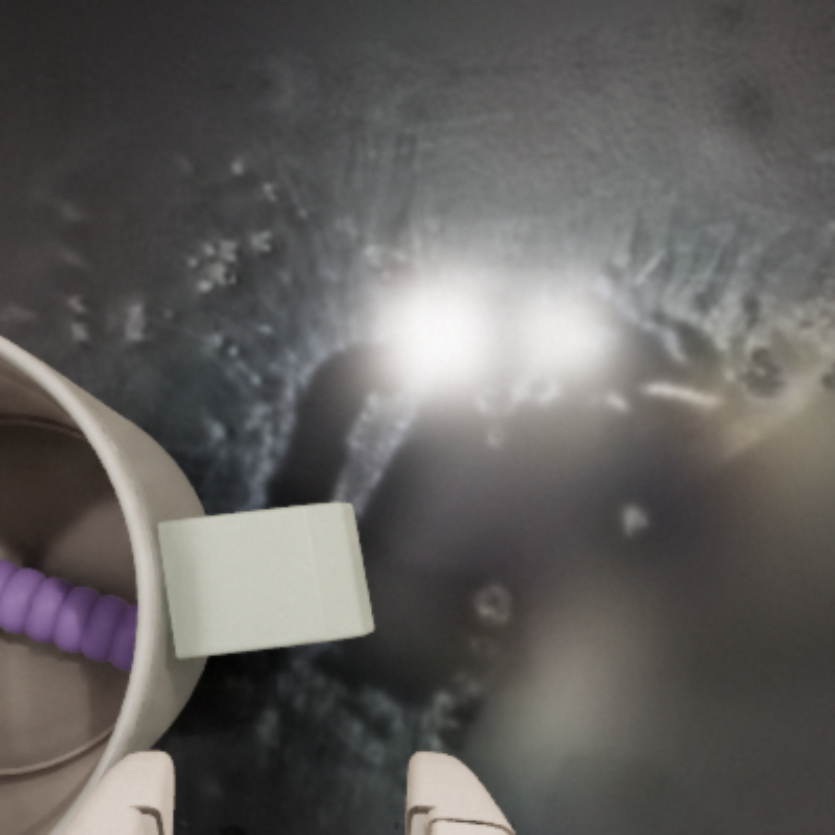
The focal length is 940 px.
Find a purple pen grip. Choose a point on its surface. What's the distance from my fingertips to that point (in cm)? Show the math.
Where the fingertips would meet: at (287, 769), depth ≈ 10.8 cm
Purple pen grip: at (57, 598), depth ≈ 19.3 cm
Forward = object depth − fingertip depth = 19.3 − 10.8 = 8.5 cm
Right of the fingertips ≈ -4.6 cm
Down from the fingertips ≈ -0.3 cm
Total distance = √(forward² + right² + down²) = √(8.5² + (-4.6)² + (-0.3)²) = 9.7 cm
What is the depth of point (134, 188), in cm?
23.5
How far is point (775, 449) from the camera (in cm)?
22.8
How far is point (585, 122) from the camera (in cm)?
24.1
